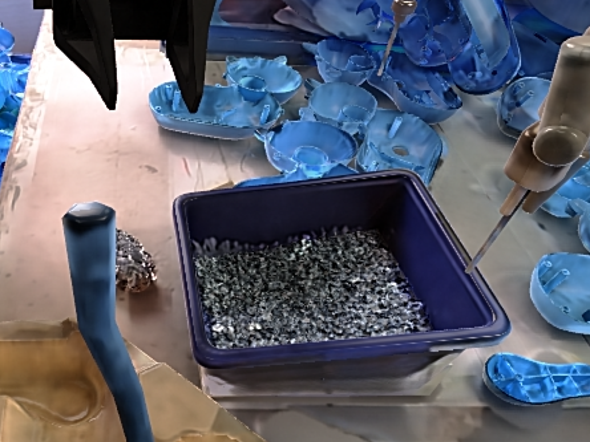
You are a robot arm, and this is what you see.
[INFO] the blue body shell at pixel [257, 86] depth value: 59.8 centimetres.
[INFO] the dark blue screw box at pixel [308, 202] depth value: 40.9 centimetres.
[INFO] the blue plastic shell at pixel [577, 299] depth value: 47.1 centimetres.
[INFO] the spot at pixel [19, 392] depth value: 28.2 centimetres.
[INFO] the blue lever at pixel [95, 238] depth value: 6.5 centimetres.
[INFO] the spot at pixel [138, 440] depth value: 9.4 centimetres.
